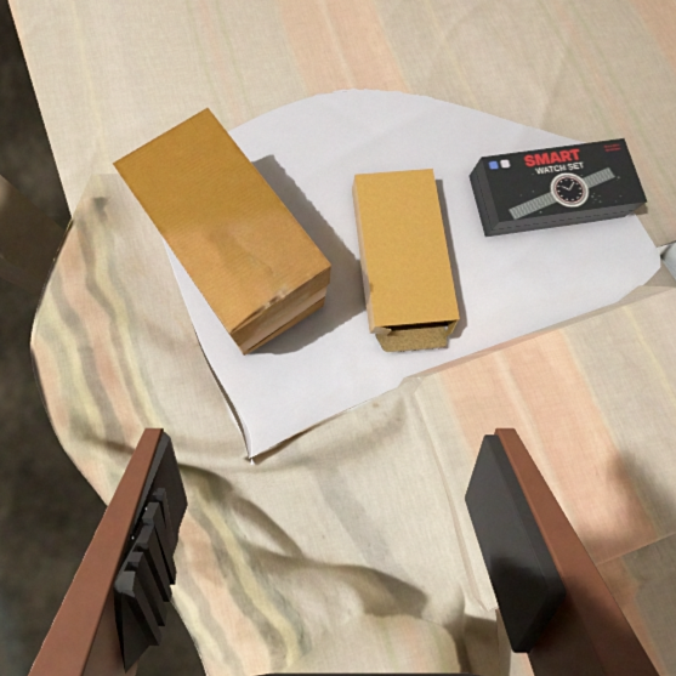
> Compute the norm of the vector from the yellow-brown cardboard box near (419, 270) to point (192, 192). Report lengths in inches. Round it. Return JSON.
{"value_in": 11}
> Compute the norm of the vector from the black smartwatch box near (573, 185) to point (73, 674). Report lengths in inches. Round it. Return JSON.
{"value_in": 26}
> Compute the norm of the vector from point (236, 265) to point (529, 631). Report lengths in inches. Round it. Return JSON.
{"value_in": 15}
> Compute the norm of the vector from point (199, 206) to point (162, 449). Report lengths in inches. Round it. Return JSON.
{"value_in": 15}
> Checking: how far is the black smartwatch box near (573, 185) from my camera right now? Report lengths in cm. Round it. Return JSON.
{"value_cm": 60}
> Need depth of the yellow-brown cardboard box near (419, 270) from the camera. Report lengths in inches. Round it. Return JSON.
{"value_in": 22}
